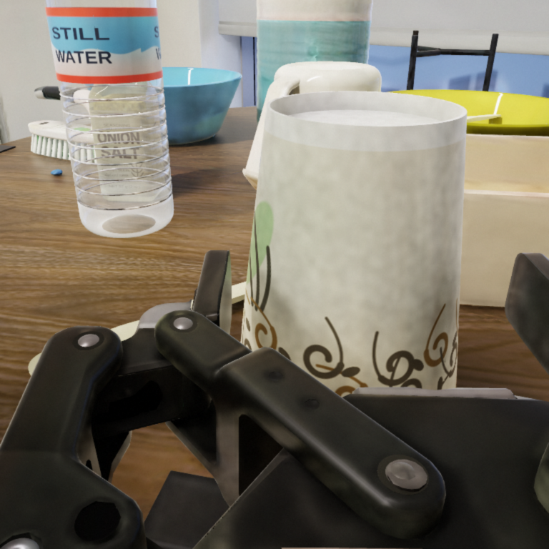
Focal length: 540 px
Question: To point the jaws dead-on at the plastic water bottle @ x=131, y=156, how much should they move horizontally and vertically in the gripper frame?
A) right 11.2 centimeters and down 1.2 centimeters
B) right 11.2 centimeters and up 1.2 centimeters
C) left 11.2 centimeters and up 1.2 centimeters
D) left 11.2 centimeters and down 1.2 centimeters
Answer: D

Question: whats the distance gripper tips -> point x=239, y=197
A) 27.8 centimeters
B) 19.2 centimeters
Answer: A

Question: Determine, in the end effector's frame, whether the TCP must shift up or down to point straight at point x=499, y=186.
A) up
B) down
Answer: B

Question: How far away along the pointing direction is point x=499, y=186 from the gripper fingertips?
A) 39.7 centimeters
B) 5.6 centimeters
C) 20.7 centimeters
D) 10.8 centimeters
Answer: C

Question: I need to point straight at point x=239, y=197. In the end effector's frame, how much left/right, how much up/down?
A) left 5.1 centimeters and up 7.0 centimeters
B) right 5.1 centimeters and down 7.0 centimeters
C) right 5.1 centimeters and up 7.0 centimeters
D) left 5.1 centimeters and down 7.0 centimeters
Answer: D

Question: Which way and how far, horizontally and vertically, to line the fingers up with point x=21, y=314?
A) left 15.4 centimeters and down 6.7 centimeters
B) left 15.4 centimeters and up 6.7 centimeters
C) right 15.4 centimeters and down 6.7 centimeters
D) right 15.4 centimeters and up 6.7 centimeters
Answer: A

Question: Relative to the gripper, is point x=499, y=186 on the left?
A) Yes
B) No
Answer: B

